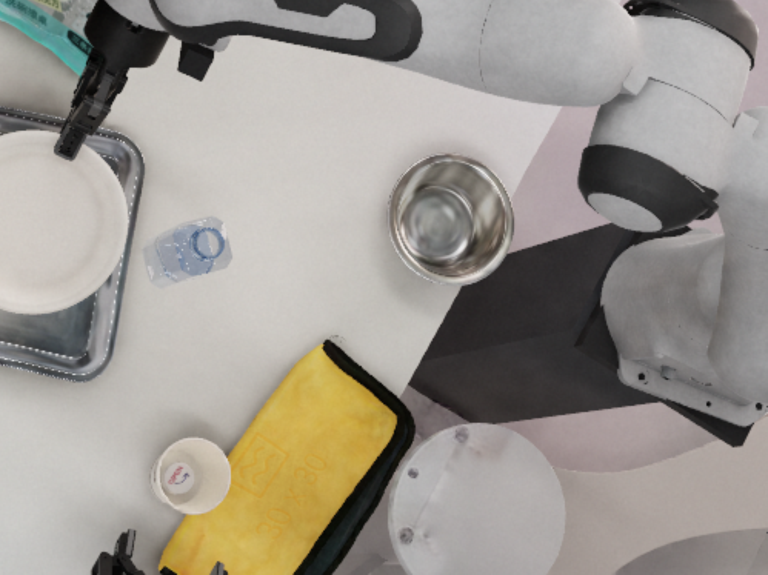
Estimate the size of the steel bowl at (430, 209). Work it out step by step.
True size ≈ 13.6 cm
Edges: (450, 152), (450, 285)
Size in the image = 285 - 152 = 133 px
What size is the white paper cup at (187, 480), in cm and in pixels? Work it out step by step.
True size ≈ 7.5 cm
Edges: (172, 508), (210, 441)
Size in the image = √((210 - 172)² + (508 - 441)²) = 77 px
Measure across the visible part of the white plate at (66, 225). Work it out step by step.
True size ≈ 17.8 cm
Edges: (32, 131), (32, 313)
Size in the image = 313 - 131 = 182 px
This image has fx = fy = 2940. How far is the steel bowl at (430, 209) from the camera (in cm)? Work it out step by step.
Depth = focal length · true size / size in the image = 2940 · 13.6 / 133 = 300.6 cm
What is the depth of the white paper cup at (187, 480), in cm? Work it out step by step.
Depth = focal length · true size / size in the image = 2940 · 7.5 / 77 = 286.4 cm
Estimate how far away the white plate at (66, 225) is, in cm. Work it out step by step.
Depth = focal length · true size / size in the image = 2940 · 17.8 / 182 = 287.5 cm
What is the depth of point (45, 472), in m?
2.913
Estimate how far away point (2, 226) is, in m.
2.817
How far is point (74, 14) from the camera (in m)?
2.966
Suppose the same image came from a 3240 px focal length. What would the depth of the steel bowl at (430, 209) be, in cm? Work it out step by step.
Depth = focal length · true size / size in the image = 3240 · 13.6 / 133 = 331.3 cm
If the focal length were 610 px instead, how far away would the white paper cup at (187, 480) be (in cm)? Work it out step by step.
Depth = focal length · true size / size in the image = 610 · 7.5 / 77 = 59.4 cm
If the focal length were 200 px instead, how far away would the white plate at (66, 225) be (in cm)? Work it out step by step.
Depth = focal length · true size / size in the image = 200 · 17.8 / 182 = 19.6 cm
